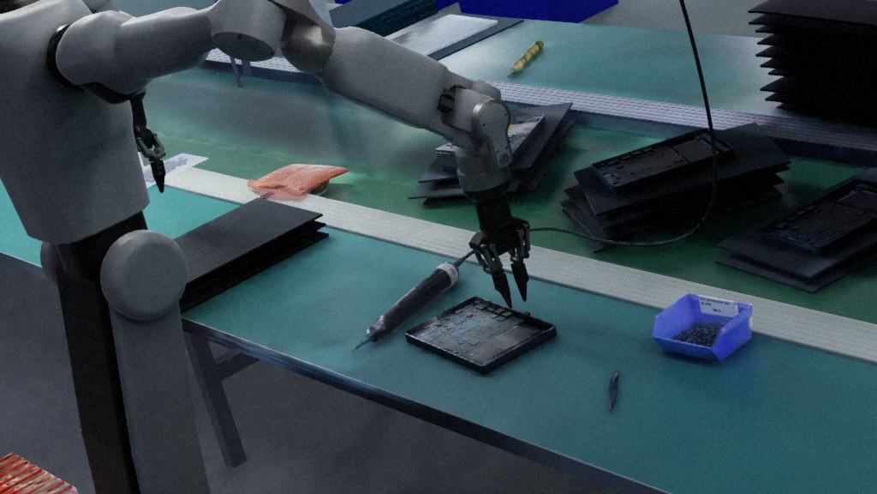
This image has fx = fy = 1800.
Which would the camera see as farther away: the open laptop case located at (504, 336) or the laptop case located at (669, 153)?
the laptop case
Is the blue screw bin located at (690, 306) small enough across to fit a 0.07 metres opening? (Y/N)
N
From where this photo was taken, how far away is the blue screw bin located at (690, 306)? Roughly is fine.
2.5 metres
